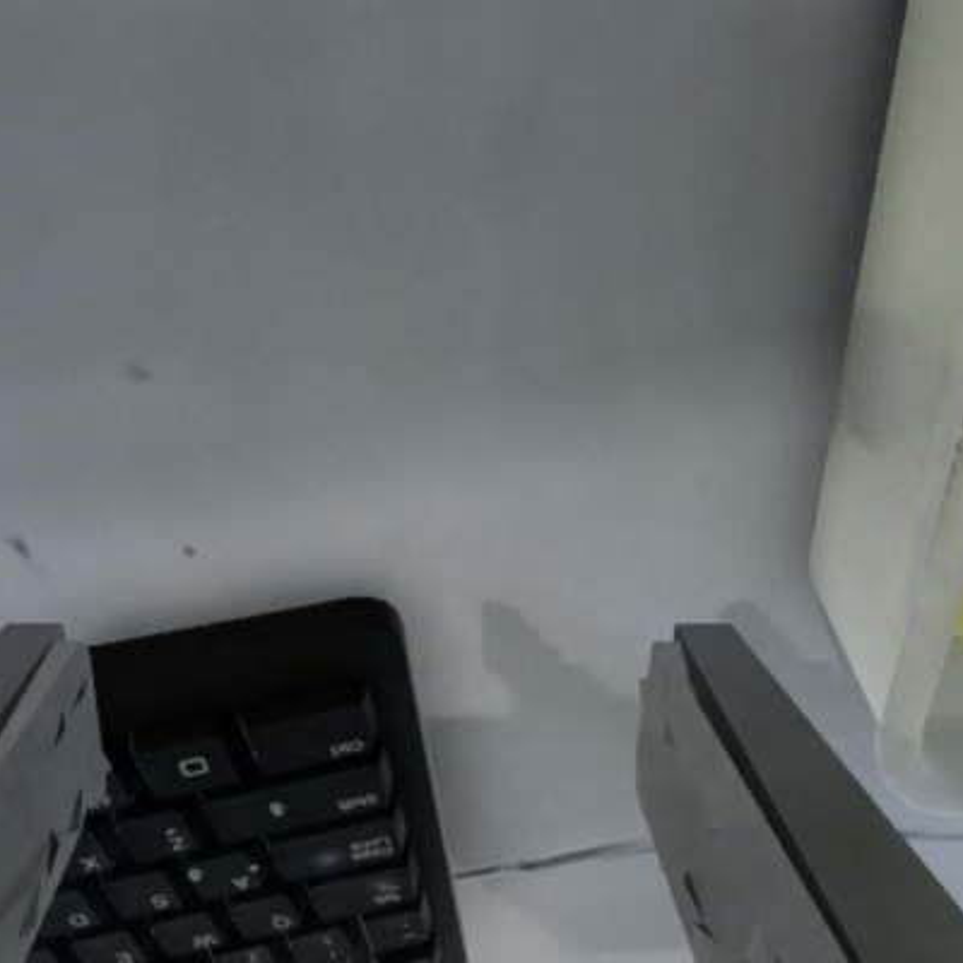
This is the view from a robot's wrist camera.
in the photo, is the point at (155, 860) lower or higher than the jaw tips Lower
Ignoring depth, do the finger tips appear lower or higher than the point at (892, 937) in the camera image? Higher
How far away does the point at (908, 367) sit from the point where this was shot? 142 mm
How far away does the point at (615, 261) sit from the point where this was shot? 156 mm
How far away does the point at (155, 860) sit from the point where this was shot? 201 mm
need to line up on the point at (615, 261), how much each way Right 40 mm and up 23 mm
